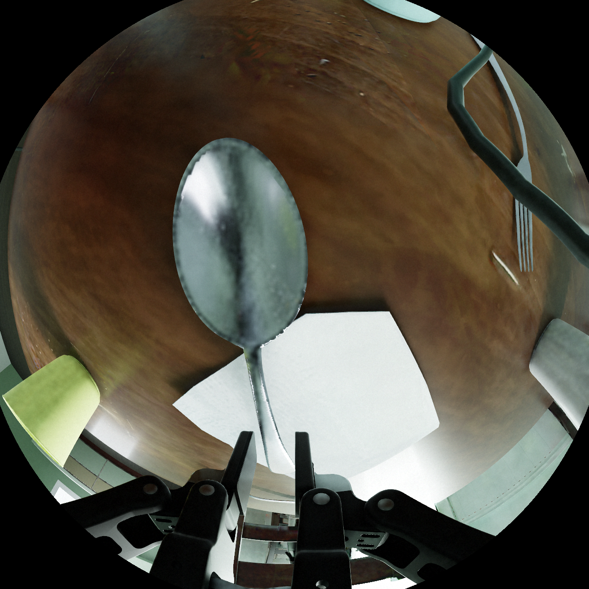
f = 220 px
the surface at x=181, y=86 compared to the lime green cup at x=73, y=387, nearer	surface at x=181, y=86
the silver spoon at x=248, y=306-to-surface at x=354, y=438 depth gap (m)	0.07
the silver spoon at x=248, y=306 to the lime green cup at x=73, y=387 dist (m)	0.18
the surface at x=125, y=430 observed depth (m)	0.15
sensor-to-surface at x=229, y=424 distance (m)	0.12
the surface at x=396, y=414 distance to camera (m)	0.13
true distance the surface at x=229, y=424 to the surface at x=452, y=245 (m)	0.17
d(the surface at x=125, y=430, the surface at x=396, y=414) (m)	0.27
